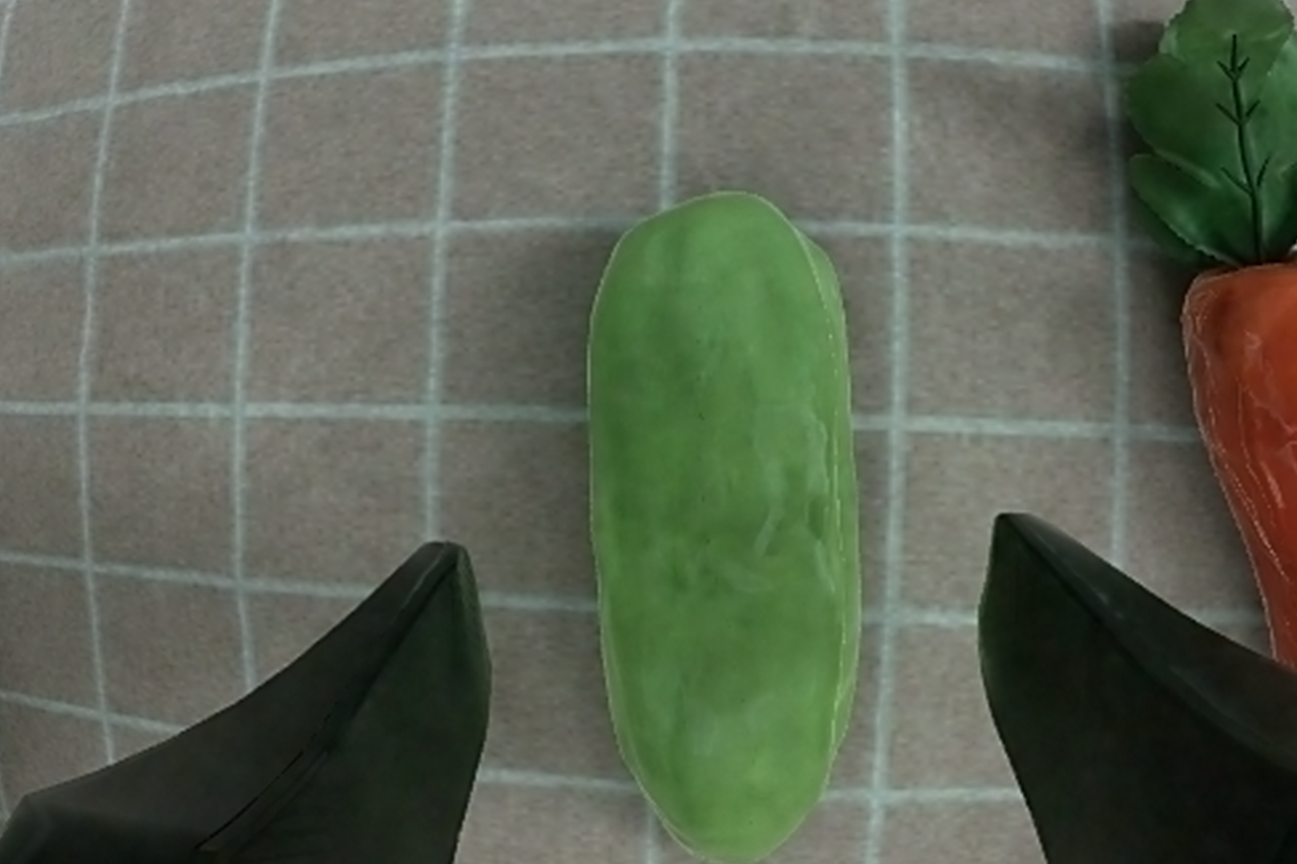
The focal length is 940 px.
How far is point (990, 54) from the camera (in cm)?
17.9
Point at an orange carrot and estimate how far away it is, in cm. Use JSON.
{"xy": [1293, 469], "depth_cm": 14.9}
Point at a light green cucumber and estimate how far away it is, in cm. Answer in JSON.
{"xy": [764, 546], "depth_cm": 14.2}
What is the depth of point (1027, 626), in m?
0.102
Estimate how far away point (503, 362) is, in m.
0.189
